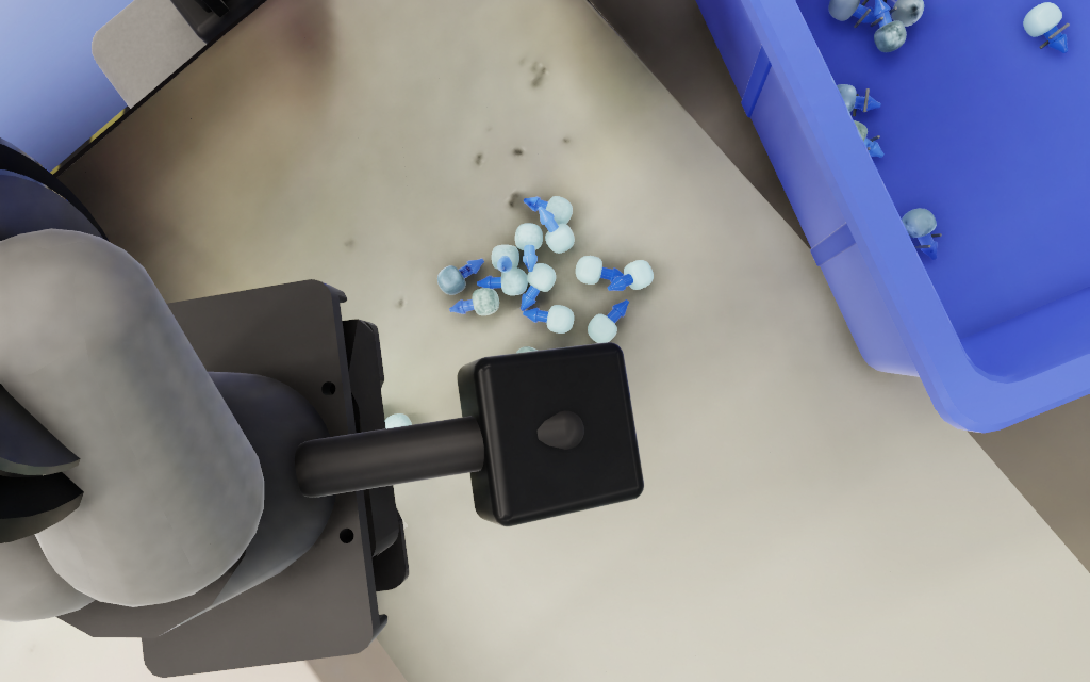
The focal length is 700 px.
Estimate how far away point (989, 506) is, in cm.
30.1
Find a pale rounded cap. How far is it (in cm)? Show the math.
Pixel: (1046, 18)
Edges: (1034, 7), (1064, 53)
Span in the image = sqrt((1064 - 1034)^2 + (53 - 7)^2) = 55 px
Actual span ≈ 2.4 cm
Distance from the camera = focal length * actual span / span in the image = 700 * 2.4 / 55 = 30.5 cm
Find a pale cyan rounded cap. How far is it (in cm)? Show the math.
Pixel: (589, 268)
Edges: (576, 270), (618, 270)
Span in the image = 618 - 576 = 42 px
Actual span ≈ 1.9 cm
Distance from the camera = focal length * actual span / span in the image = 700 * 1.9 / 42 = 31.7 cm
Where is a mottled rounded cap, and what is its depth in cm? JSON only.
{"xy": [888, 41], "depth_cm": 30.4}
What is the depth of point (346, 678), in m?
0.280
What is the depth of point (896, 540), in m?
0.304
